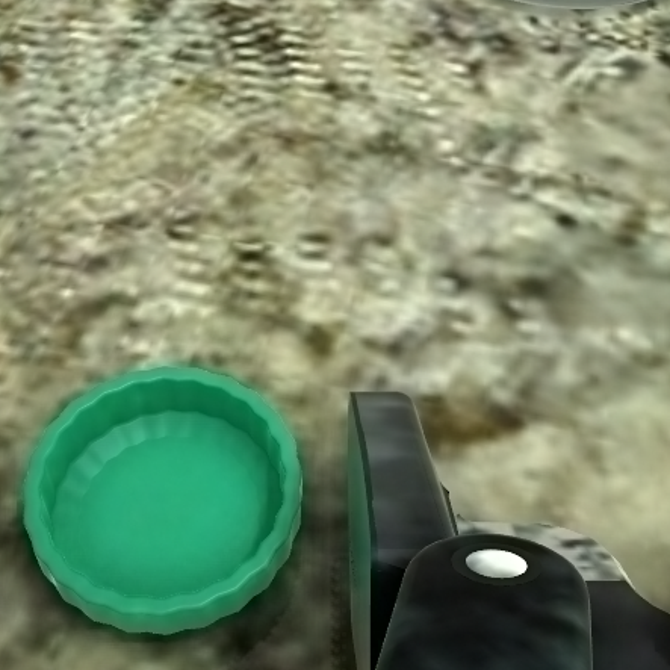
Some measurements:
pixel x=112, y=392 distance from viewpoint: 0.123 m.
the small green cap at x=165, y=536/pixel x=421, y=433 closer to camera: Pixel x=421, y=433.
pixel x=197, y=593 distance from lens: 0.108 m.
depth margin pixel x=38, y=17 over pixel x=460, y=230: 0.029 m.
depth of pixel x=307, y=68: 0.178 m.
pixel x=626, y=161 observed depth: 0.166 m.
range pixel x=460, y=230 to the small green cap at x=165, y=536: 0.065 m.
